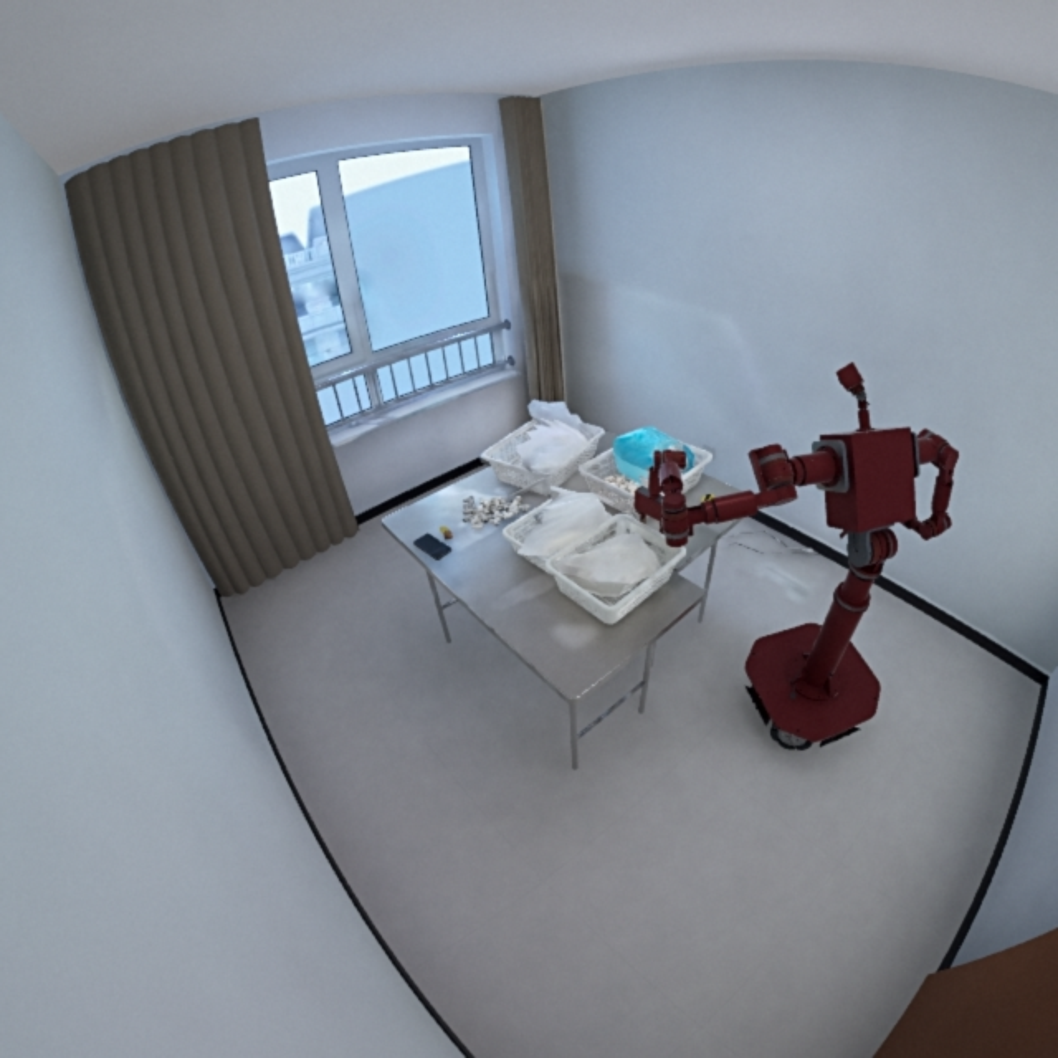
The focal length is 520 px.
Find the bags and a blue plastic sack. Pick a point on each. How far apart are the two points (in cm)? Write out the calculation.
Bags: at (617, 562), depth ≈ 161.0 cm
Blue plastic sack: at (638, 442), depth ≈ 204.7 cm
Difference in the image plane ≈ 49.0 cm
Depth difference = 204.7 - 161.0 = 43.7 cm
Straight-line distance = √(difference in the image plane² + depth difference²) = √(49.0² + 43.7²) = 65.7 cm
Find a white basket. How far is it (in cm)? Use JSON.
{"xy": [572, 586], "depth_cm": 154.7}
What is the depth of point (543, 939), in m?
1.377
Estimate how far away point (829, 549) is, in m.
2.717
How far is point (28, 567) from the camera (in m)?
0.568
